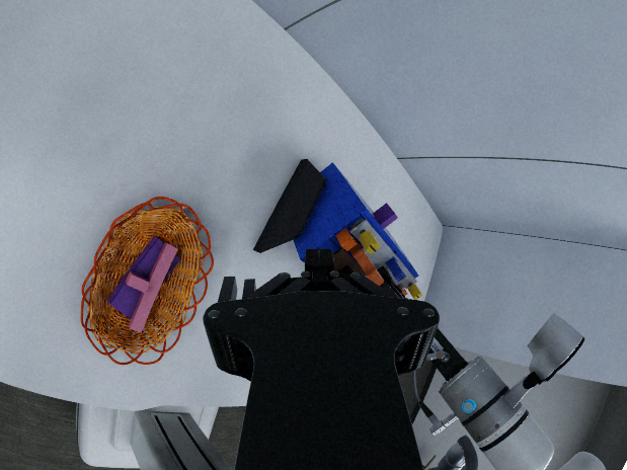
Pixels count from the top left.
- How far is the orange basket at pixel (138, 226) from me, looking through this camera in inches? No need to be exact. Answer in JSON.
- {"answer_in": 10}
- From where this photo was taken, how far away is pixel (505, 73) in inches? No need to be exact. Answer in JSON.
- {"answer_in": 11}
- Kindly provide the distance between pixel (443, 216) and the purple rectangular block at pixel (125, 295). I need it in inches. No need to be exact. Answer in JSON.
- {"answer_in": 35}
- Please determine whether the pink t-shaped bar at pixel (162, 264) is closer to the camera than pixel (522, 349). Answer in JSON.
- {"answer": true}
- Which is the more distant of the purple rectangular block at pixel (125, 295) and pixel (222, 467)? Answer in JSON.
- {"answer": "pixel (222, 467)"}
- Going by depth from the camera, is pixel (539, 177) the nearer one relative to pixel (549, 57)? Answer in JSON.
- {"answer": false}
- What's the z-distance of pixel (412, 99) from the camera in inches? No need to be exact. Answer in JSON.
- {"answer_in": 17}
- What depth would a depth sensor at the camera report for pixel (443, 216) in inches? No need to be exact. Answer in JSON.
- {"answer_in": 33}
